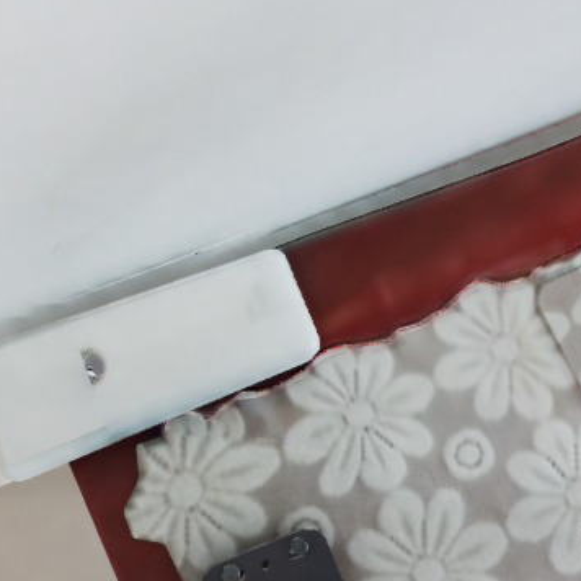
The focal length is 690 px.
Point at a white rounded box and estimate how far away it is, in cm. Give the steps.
Position in the image: (57, 416)
Edges: (122, 298), (164, 422)
Span in pixels = sqrt((164 - 122)^2 + (422 - 298)^2) = 131 px
Real span: about 7.3 cm
Depth = focal length * real span / span in pixels = 690 * 7.3 / 131 = 38.5 cm
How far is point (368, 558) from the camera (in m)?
0.390
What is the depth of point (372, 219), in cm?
42.7
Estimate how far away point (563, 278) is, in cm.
42.6
